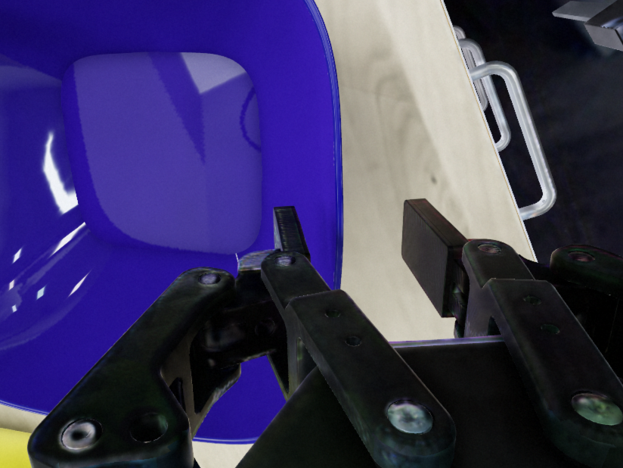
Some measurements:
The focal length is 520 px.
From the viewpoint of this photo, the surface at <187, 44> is 224 millimetres away.
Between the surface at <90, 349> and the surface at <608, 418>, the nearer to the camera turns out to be the surface at <608, 418>.
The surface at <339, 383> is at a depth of 83 millimetres.
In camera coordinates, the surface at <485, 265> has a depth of 124 millimetres.
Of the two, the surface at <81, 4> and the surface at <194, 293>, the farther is the surface at <81, 4>.
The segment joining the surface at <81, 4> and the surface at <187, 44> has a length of 48 millimetres.
